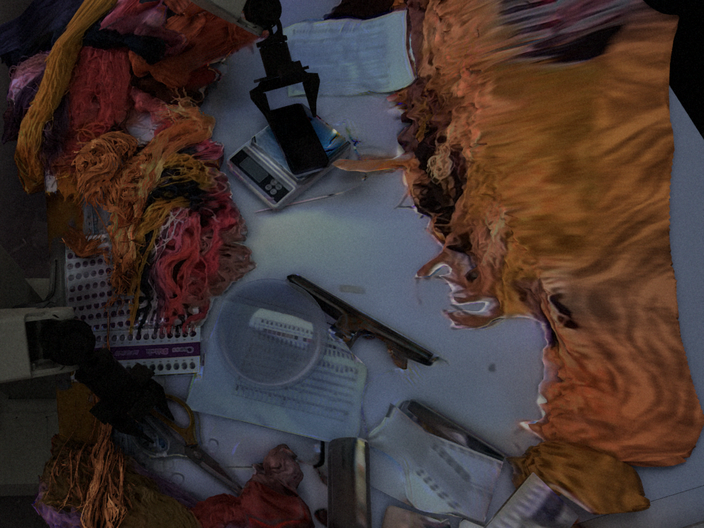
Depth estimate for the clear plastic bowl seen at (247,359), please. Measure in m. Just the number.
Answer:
1.105
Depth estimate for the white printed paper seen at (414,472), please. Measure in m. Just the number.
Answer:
1.015
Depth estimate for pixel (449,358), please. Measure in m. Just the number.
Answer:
1.140
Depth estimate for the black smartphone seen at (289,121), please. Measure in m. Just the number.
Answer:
1.302
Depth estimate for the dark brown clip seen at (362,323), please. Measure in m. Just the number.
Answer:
1.130
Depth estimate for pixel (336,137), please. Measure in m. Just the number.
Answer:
1.304
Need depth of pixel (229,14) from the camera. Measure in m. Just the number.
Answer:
1.165
